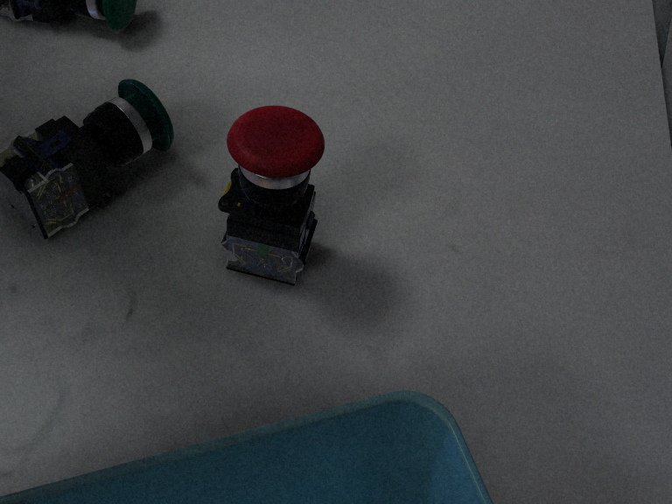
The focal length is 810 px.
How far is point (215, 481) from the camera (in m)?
0.22
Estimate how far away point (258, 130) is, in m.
0.32
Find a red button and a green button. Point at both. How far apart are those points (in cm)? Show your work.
Red button: pixel (277, 184), depth ≈ 31.8 cm
Green button: pixel (38, 169), depth ≈ 34.8 cm
Offset in the image plane ≈ 10.5 cm
Depth offset = 34.8 − 31.8 = 3.0 cm
Distance = √(offset in the image plane² + depth offset²) = √(10.5² + 3.0²) = 10.9 cm
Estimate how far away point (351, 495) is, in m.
0.26
